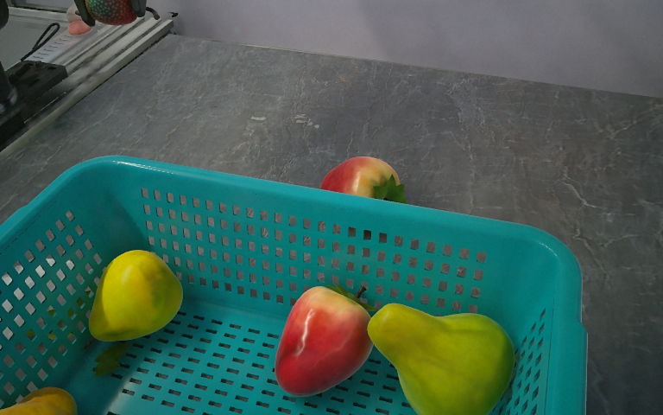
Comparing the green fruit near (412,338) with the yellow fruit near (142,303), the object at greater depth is the yellow fruit.
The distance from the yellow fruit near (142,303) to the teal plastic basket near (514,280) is 0.249 meters.
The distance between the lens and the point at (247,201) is 0.426 meters.
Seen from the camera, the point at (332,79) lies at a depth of 0.753 meters.
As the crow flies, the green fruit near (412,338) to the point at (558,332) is 0.084 meters.
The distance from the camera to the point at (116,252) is 0.476 meters.
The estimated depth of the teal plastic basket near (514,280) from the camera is 0.384 meters.
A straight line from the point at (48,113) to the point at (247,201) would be 0.423 meters long.
